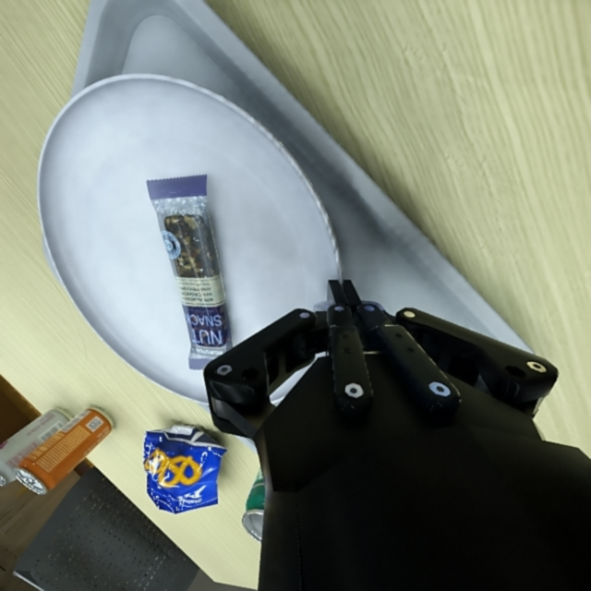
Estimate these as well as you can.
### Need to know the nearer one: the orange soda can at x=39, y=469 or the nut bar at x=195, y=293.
the nut bar

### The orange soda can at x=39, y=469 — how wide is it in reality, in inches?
about 2.2 inches

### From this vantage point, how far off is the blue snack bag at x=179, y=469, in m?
about 0.332 meters

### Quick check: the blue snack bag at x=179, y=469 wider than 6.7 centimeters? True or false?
true

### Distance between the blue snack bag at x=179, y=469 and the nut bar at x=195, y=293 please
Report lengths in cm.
about 27.4 centimeters

